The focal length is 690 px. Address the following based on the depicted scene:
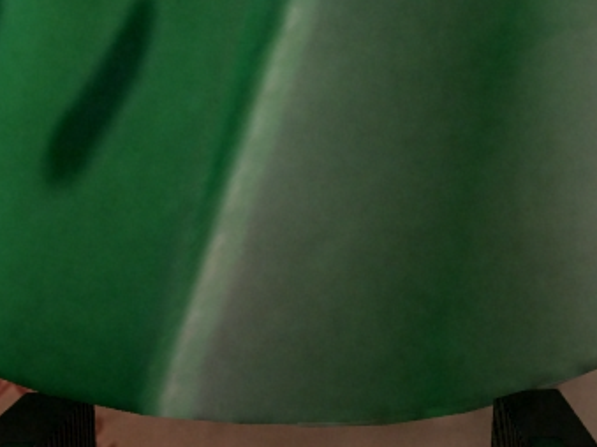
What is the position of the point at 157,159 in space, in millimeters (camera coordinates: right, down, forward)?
(-16, -8, 84)

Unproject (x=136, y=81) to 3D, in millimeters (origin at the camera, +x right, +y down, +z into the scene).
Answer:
(-20, -18, 87)

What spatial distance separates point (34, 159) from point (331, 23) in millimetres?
40

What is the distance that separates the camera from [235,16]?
8.7 centimetres

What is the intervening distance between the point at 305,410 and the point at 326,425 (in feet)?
0.125

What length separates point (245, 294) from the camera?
77 millimetres

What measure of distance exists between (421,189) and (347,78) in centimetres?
1.6

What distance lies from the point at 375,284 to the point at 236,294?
0.015m

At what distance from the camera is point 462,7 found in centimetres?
8.1

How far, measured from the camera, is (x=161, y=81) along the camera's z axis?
0.086 m

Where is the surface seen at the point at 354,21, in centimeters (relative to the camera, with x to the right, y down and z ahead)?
(0.7, -2.5, 8.3)

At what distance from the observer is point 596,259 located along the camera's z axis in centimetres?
7.1

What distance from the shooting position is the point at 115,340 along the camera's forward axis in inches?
3.11

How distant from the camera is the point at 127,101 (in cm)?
8.6

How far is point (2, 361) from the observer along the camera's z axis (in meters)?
0.081

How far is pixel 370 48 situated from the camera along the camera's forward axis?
8.2 centimetres

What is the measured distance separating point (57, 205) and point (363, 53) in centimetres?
4.1
